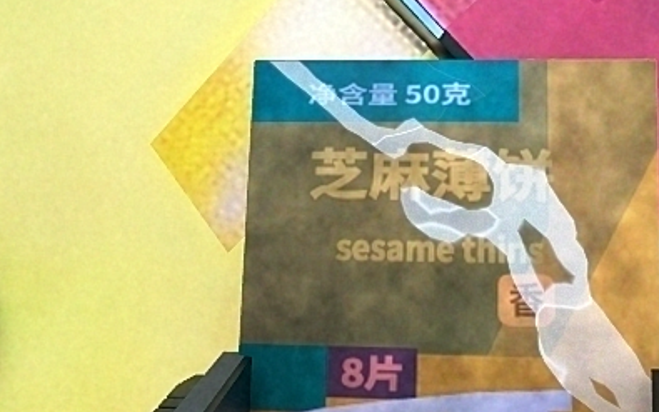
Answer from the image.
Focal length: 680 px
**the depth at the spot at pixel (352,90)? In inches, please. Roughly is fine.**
Depth: 6 in.

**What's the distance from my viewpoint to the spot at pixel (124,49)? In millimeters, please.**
Estimated at 253 mm.

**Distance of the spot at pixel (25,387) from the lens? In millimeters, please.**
Close to 250 mm.

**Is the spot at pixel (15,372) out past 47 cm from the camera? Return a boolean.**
False

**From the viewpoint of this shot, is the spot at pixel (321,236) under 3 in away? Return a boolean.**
False

